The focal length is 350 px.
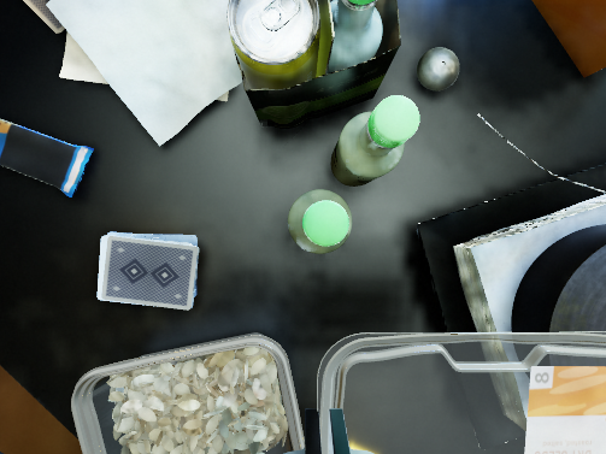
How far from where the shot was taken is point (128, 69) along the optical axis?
34.3 centimetres

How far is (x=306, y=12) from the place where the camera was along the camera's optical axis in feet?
0.69

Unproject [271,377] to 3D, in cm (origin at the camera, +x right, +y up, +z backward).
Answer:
(-2.8, -13.7, -32.0)

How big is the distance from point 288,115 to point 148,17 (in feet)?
0.58

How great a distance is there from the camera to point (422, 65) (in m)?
0.33

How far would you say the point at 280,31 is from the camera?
0.21 metres

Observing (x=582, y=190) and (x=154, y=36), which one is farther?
(x=154, y=36)

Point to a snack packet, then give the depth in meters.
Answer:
[13,140], 0.341 meters

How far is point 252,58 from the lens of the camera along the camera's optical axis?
0.682 feet

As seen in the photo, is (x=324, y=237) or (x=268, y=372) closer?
(x=324, y=237)

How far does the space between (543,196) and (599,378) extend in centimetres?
19.5

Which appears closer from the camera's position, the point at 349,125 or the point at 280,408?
the point at 349,125

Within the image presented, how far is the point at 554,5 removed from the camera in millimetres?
332

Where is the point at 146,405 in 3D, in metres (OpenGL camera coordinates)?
(-0.141, -0.160, -0.317)

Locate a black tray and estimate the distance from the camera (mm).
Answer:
[554, 194], 320 mm

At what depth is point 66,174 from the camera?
344 mm

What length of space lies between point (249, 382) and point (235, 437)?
5.9 centimetres

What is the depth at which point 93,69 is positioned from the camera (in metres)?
0.35

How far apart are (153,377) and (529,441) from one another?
288 millimetres
